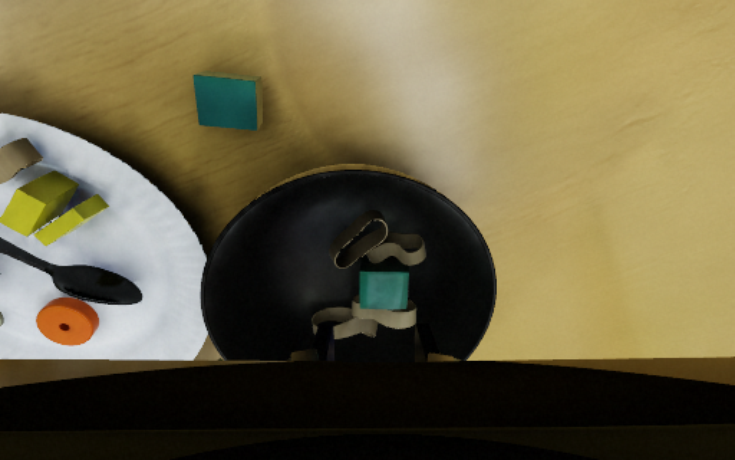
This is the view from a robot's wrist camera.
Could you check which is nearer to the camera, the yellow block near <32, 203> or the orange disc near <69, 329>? yellow block
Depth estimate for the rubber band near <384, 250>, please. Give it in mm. 260
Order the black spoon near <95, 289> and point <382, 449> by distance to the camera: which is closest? point <382, 449>
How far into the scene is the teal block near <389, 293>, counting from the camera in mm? 263
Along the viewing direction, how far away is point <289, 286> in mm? 276
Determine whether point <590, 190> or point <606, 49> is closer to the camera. point <606, 49>
